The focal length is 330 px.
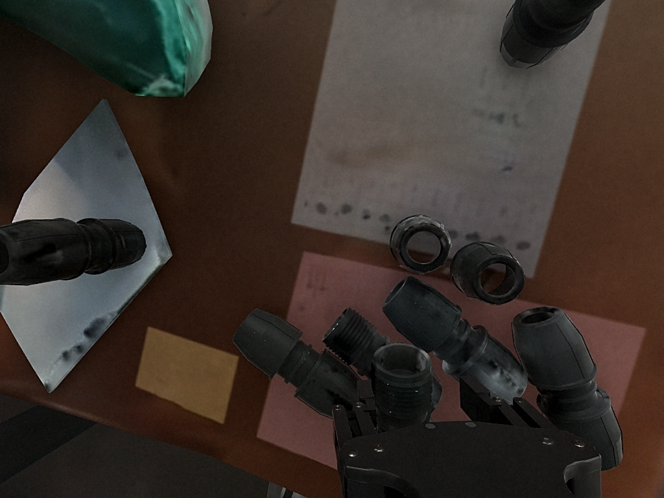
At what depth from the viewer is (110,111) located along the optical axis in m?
0.299

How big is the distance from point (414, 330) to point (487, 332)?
0.181 feet

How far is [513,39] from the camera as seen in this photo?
0.719ft

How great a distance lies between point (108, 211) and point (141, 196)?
0.039m

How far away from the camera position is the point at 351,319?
256 millimetres

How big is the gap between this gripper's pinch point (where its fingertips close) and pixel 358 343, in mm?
74

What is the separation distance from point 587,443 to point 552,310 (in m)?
0.148

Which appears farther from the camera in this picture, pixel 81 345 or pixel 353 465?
pixel 81 345

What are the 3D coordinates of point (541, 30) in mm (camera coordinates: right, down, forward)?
(129, -135, 203)

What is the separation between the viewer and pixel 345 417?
0.483 feet

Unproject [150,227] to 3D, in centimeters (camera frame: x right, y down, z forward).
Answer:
(-16.7, -2.0, 30.2)

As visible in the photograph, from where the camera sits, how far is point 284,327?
0.272 m

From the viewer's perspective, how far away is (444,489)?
96 millimetres

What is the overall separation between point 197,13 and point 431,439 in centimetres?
29.5

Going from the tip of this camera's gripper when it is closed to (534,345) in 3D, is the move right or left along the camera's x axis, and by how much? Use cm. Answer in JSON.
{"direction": "right", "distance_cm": 9.6}

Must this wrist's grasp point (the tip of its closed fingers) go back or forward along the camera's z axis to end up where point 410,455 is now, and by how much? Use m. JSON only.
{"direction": "back", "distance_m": 0.069}

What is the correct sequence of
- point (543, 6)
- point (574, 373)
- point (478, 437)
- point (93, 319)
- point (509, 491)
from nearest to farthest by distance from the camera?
point (509, 491) → point (478, 437) → point (543, 6) → point (574, 373) → point (93, 319)

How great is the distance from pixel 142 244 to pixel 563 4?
0.345 metres

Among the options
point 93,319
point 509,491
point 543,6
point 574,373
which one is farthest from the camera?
point 93,319

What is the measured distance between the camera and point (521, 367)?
0.241 metres

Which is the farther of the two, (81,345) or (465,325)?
(81,345)

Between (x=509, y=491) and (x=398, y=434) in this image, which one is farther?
(x=398, y=434)

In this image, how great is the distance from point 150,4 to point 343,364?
283 mm

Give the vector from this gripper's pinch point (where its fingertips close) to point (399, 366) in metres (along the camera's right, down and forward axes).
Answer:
(-0.001, -0.001, 0.044)

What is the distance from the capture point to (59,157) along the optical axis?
1.027 ft

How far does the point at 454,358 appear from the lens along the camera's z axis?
0.796 feet

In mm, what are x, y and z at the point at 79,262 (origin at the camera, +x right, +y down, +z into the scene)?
(-182, 10, 237)
